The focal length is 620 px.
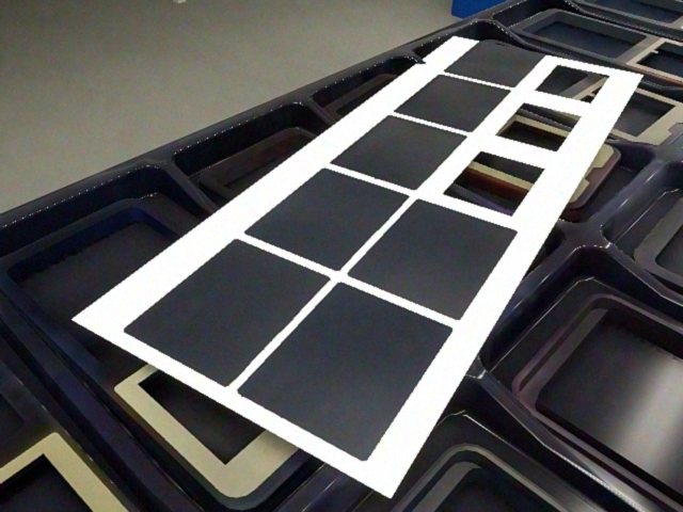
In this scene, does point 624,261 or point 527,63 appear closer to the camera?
point 624,261

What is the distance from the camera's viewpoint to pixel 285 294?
0.151 meters

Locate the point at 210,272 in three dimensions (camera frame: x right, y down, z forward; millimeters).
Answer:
(-33, 4, 157)

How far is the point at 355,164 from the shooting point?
0.199 metres

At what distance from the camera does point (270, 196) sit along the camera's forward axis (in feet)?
0.614

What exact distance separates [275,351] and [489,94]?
0.151 m

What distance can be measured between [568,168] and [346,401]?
0.119 m

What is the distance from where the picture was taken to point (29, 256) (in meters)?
0.168

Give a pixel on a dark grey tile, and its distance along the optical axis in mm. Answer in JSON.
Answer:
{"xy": [445, 252], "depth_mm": 164}

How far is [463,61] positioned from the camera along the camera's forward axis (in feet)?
0.872

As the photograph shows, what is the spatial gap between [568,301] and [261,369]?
0.088m

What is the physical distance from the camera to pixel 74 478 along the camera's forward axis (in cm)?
11.9

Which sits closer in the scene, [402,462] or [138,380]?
[402,462]

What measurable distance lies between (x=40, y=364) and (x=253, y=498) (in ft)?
0.205

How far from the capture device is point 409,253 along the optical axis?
16.4 centimetres

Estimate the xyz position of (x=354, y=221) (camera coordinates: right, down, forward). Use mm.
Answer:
(4, -10, 175)

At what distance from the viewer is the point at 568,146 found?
0.211 metres

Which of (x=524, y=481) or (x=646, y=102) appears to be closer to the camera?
(x=524, y=481)
